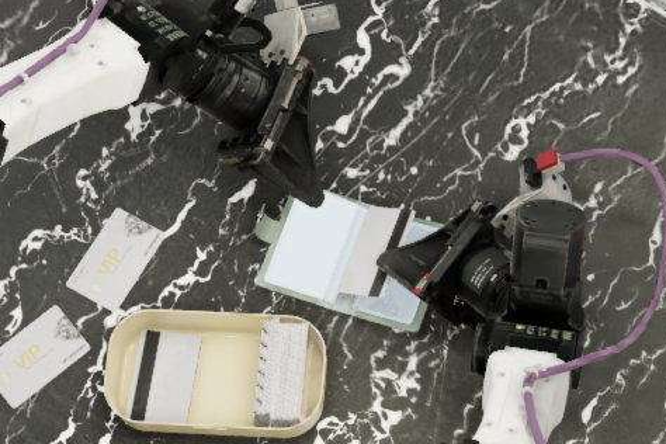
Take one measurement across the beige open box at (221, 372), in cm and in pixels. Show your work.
Actual size ≈ 19.2 cm
Edges: (105, 367), (325, 378)
Size in the image = √((325 − 105)² + (378 − 367)²) = 220 px
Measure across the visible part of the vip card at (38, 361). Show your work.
Actual size ≈ 5.3 cm
Edges: (17, 334), (52, 379)
Size in the image = √((52 − 17)² + (379 − 334)²) = 57 px
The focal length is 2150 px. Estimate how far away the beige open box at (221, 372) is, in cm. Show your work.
Depth = focal length × actual size ÷ size in the image = 2150 × 19.2 ÷ 220 = 187.6 cm
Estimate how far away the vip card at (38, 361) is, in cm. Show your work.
Depth = focal length × actual size ÷ size in the image = 2150 × 5.3 ÷ 57 = 199.9 cm
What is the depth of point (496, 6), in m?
2.02
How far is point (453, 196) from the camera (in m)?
1.95
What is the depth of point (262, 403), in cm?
183.0
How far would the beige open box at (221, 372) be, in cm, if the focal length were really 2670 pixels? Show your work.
Depth = focal length × actual size ÷ size in the image = 2670 × 19.2 ÷ 220 = 233.0 cm
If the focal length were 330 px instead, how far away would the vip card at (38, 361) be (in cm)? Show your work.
Depth = focal length × actual size ÷ size in the image = 330 × 5.3 ÷ 57 = 30.7 cm
